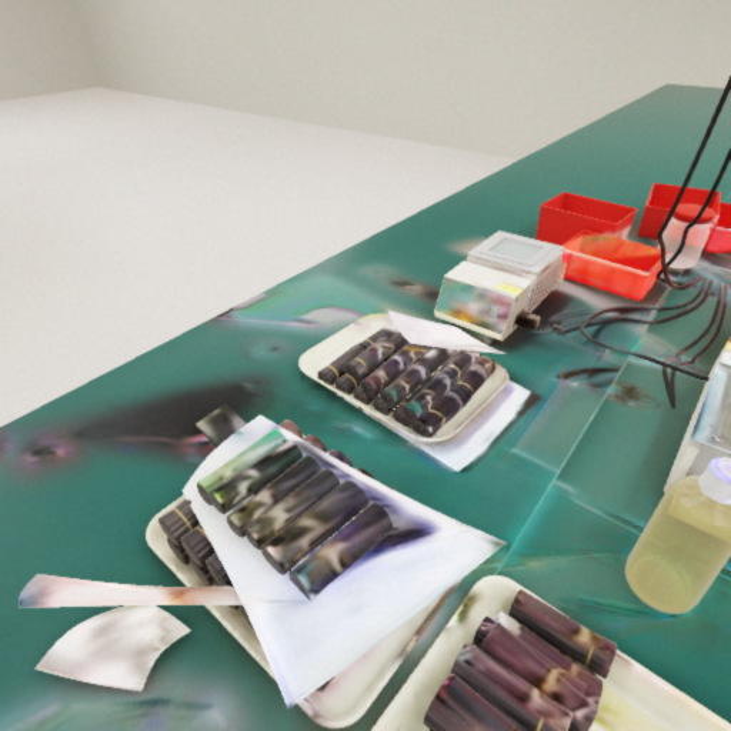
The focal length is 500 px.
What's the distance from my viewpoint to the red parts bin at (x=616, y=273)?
99 cm
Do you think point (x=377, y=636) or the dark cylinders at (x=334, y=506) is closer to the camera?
Point (x=377, y=636)
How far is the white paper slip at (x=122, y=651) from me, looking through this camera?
46 cm
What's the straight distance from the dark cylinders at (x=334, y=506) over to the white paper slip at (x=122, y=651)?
24 cm
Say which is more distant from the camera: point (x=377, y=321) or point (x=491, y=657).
Point (x=377, y=321)
